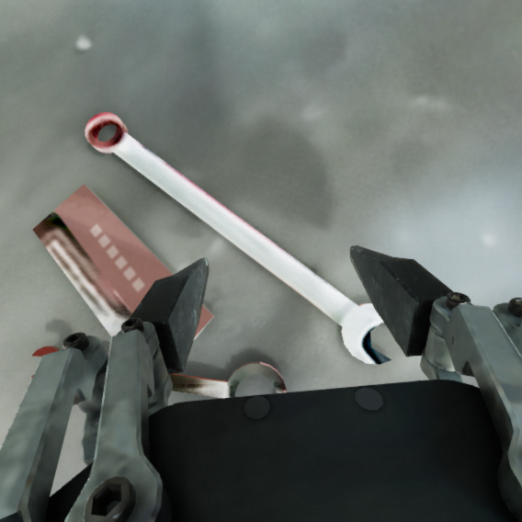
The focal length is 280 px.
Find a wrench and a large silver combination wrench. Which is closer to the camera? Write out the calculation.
Wrench: pixel (180, 384), depth: about 14.3 cm
Large silver combination wrench: pixel (139, 158), depth: about 16.5 cm
Compare the depths: 14.3 < 16.5
Answer: wrench
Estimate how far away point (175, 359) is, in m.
0.085
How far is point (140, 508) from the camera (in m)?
0.032
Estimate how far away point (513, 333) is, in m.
0.064
